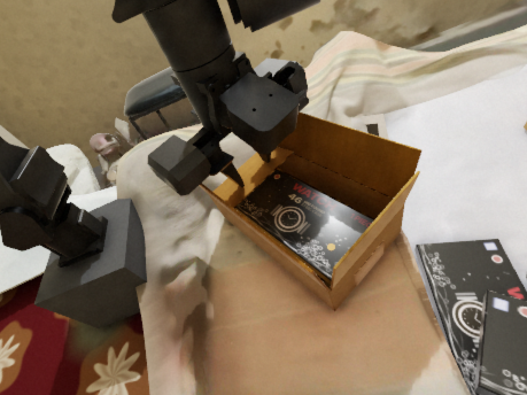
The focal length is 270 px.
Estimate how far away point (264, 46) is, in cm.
139.1
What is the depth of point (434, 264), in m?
0.322
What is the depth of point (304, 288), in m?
0.297
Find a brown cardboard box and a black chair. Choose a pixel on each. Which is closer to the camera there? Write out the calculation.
Brown cardboard box: at (322, 146), depth ≈ 30.9 cm
Black chair: at (148, 99), depth ≈ 110.7 cm
Depths: 30.9 < 110.7
Closer to the camera: brown cardboard box
